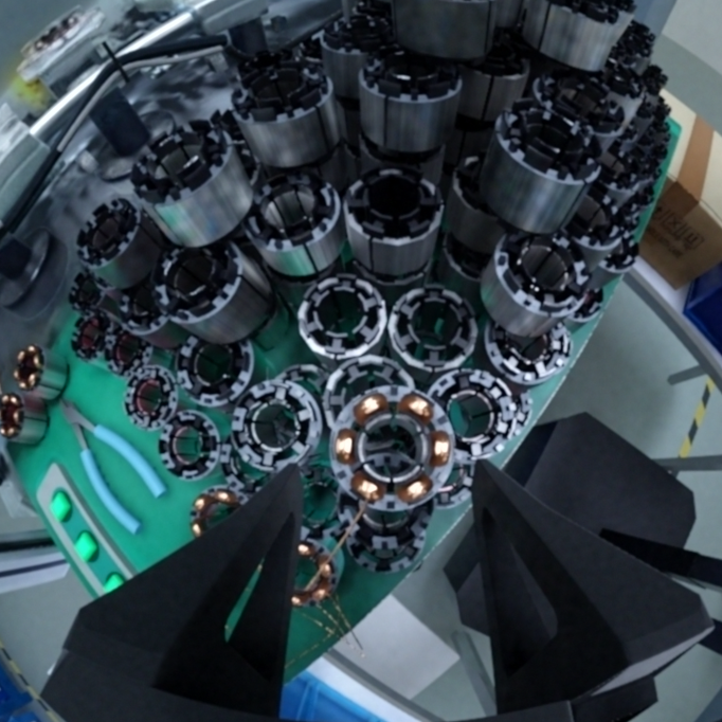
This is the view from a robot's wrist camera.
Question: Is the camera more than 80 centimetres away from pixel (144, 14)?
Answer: No.

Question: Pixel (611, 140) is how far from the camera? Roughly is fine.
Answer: Its depth is about 10 centimetres.

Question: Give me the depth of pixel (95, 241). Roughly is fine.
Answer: 14 centimetres from the camera.

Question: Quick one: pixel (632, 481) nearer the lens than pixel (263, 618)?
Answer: No.

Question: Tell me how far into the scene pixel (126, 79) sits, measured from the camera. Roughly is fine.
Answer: 11 centimetres or so.

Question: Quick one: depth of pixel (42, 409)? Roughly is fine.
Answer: The depth is 21 centimetres.

